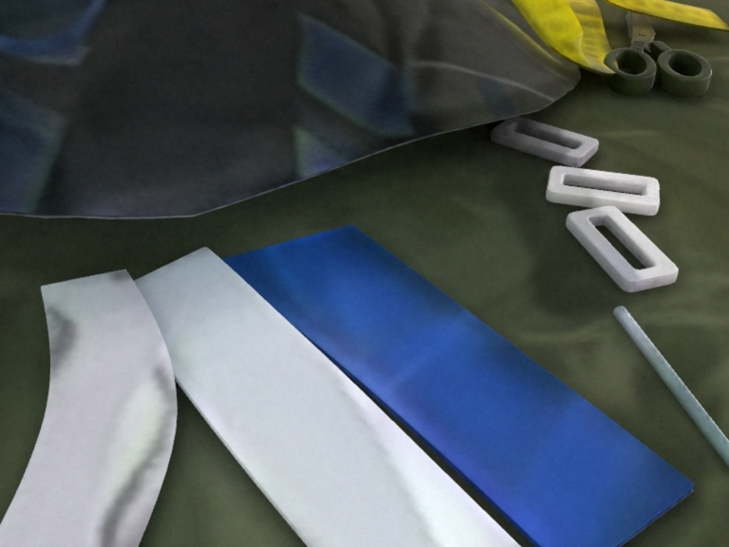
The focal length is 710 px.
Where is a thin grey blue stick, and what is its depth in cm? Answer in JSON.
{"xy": [709, 433], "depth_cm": 14.9}
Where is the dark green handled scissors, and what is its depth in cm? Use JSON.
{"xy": [645, 75], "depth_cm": 28.2}
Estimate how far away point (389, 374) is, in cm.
16.5
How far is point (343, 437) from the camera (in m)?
0.148
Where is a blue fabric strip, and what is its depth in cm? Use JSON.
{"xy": [414, 368], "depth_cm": 16.6}
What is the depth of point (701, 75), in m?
0.279
